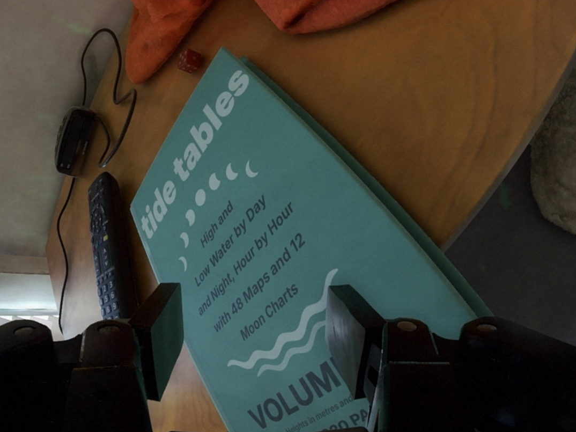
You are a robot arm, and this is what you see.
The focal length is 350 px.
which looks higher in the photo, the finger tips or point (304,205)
In the photo, point (304,205) appears higher than the finger tips.
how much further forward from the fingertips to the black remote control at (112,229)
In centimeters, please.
That'd be 20.6 centimetres.
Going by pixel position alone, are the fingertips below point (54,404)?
No.
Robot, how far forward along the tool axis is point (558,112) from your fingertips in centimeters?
Point (558,112): 9.7 centimetres.
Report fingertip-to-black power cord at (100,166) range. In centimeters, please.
I'd put it at 28.4 centimetres.
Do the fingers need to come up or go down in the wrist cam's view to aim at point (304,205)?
The answer is up.
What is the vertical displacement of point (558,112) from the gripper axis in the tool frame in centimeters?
Nudge it 10.1 centimetres up.
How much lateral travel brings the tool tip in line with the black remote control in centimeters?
Roughly 13.4 centimetres left.
